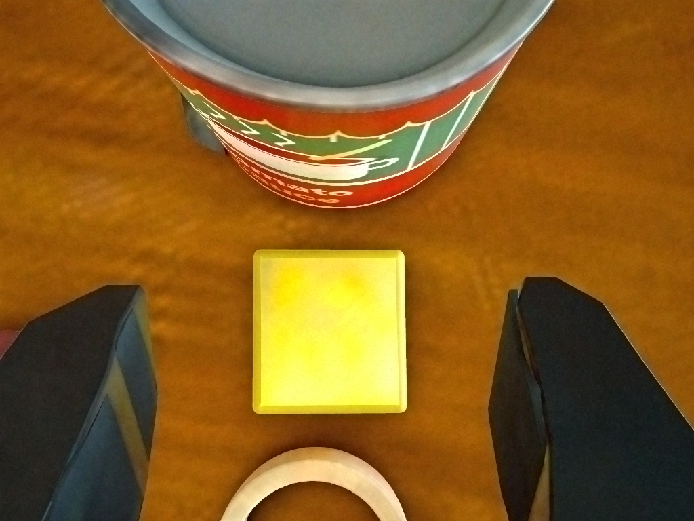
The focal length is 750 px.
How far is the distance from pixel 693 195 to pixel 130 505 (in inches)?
5.56

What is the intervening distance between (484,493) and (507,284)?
0.155 ft

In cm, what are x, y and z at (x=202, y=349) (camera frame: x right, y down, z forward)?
(-3.3, 2.0, 17.1)

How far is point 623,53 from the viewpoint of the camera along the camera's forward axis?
0.176m

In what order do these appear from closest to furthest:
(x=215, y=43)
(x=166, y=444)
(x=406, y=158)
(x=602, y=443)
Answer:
(x=602, y=443) < (x=215, y=43) < (x=406, y=158) < (x=166, y=444)

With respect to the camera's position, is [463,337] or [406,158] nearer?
[406,158]

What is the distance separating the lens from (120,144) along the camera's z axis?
6.88 inches

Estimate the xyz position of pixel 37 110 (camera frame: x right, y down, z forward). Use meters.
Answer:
(-0.072, -0.035, 0.176)

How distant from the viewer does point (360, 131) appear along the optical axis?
10.6cm

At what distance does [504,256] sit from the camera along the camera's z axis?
0.566ft

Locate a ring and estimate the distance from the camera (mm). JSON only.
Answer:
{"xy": [244, 498], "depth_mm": 153}

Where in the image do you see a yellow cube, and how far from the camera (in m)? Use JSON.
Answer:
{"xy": [303, 311], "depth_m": 0.142}

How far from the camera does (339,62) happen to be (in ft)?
0.338

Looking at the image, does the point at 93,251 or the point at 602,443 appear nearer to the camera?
the point at 602,443

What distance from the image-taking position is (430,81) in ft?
0.304

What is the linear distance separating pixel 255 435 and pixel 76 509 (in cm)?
9.7

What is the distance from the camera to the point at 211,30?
10.4 cm

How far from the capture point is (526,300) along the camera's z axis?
9.3 cm

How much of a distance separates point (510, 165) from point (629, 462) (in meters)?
0.109
